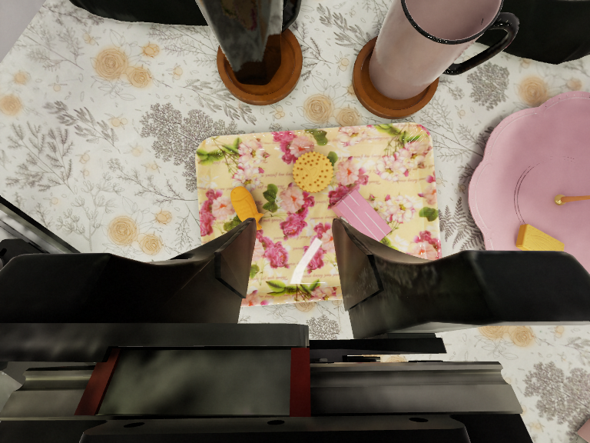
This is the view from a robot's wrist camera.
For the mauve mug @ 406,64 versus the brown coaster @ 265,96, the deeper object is the brown coaster.
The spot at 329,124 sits 26 cm from the camera.
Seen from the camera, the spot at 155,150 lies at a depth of 26 cm.
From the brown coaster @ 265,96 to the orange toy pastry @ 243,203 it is 14 cm.
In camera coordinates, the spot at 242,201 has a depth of 24 cm.
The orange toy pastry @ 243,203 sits 24 cm from the camera.
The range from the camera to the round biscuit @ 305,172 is 25 cm.
